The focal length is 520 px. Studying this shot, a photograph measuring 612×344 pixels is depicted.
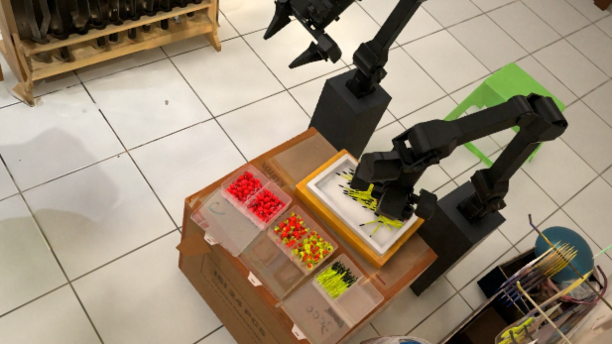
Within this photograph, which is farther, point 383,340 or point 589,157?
point 589,157

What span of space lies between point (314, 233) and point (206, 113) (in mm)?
769

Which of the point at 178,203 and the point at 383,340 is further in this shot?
the point at 178,203

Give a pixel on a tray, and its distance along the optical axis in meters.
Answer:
(332,206), 1.186 meters

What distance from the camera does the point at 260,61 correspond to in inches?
76.51

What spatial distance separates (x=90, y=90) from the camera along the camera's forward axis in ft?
5.539

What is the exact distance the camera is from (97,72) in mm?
1735

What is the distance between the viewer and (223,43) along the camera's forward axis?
76.90 inches

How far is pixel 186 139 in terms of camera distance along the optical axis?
65.74 inches

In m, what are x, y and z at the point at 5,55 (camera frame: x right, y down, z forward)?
(-0.923, -0.360, 1.634)

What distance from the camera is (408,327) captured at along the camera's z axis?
148.4 cm

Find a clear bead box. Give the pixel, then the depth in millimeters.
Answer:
(226,218), 1130 millimeters

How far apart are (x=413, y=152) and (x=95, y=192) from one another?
0.937 meters

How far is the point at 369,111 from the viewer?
1.467 m

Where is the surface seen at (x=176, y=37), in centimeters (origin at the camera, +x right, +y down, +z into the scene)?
(-44.3, -46.1, 179.4)

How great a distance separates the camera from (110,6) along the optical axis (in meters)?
1.567

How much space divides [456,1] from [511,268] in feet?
4.723

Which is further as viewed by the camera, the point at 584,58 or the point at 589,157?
the point at 584,58

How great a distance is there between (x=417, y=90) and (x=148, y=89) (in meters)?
1.016
